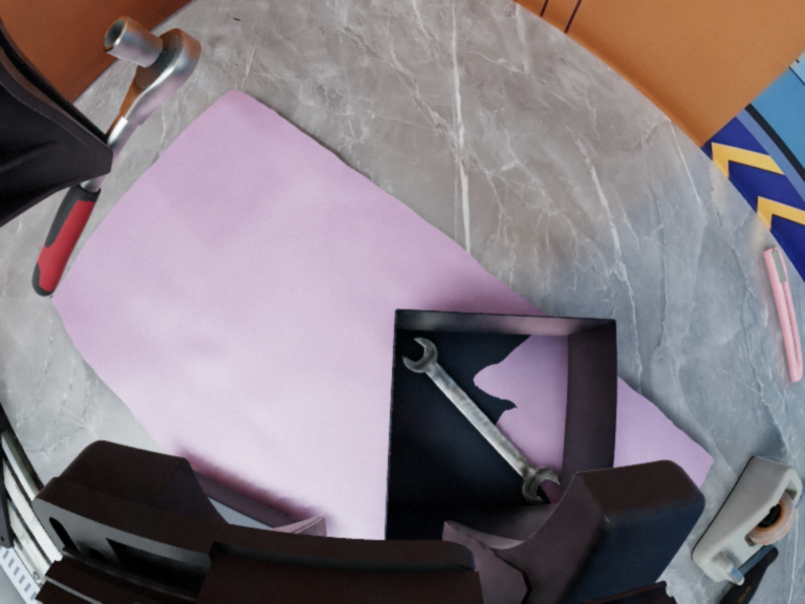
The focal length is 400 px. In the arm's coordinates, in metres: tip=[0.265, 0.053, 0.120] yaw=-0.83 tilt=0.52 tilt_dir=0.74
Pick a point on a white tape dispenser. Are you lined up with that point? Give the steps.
White tape dispenser: pixel (751, 513)
Going straight down, the gripper lands at: (386, 499)
Error right in the picture ~ 0.308 m
Error up in the picture ~ -0.066 m
Picture right, in the arm's axes = (cos(yaw), sin(yaw)) = (cos(-0.83), sin(-0.83)) = (0.675, -0.738)
Picture up, in the arm's axes = (-sin(yaw), cos(yaw)) = (0.738, 0.675)
Move = error right * picture right + error up * picture up = 0.308 * (0.675, -0.738) + (-0.066) * (0.738, 0.675) = (0.159, -0.272) m
Goal = tip + move = (0.265, 0.053) + (0.159, -0.272) = (0.424, -0.219) m
Length of the move = sqrt(0.159**2 + (-0.272)**2) = 0.315 m
Lined up (within 0.02 m)? 0.315 >= 0.02, so no
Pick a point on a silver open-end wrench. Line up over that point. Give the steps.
Silver open-end wrench: pixel (499, 438)
Going straight down, the gripper lands at: (386, 499)
Error right in the picture ~ 0.074 m
Error up in the picture ~ 0.022 m
Picture right, in the arm's axes = (cos(yaw), sin(yaw)) = (cos(-0.83), sin(-0.83)) = (0.675, -0.738)
Picture up, in the arm's axes = (-sin(yaw), cos(yaw)) = (0.738, 0.675)
Move = error right * picture right + error up * picture up = 0.074 * (0.675, -0.738) + 0.022 * (0.738, 0.675) = (0.066, -0.040) m
Goal = tip + move = (0.265, 0.053) + (0.066, -0.040) = (0.331, 0.013) m
Length of the move = sqrt(0.066**2 + (-0.040)**2) = 0.077 m
Already lined up (within 0.02 m)? 0.077 >= 0.02, so no
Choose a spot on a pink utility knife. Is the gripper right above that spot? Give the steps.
Pink utility knife: pixel (779, 282)
Going straight down, the gripper lands at: (386, 499)
Error right in the picture ~ 0.391 m
Error up in the picture ~ 0.144 m
Picture right, in the arm's axes = (cos(yaw), sin(yaw)) = (cos(-0.83), sin(-0.83)) = (0.675, -0.738)
Picture up, in the arm's axes = (-sin(yaw), cos(yaw)) = (0.738, 0.675)
Move = error right * picture right + error up * picture up = 0.391 * (0.675, -0.738) + 0.144 * (0.738, 0.675) = (0.370, -0.191) m
Goal = tip + move = (0.265, 0.053) + (0.370, -0.191) = (0.635, -0.138) m
Length of the move = sqrt(0.370**2 + (-0.191)**2) = 0.416 m
Lined up (within 0.02 m)? 0.416 >= 0.02, so no
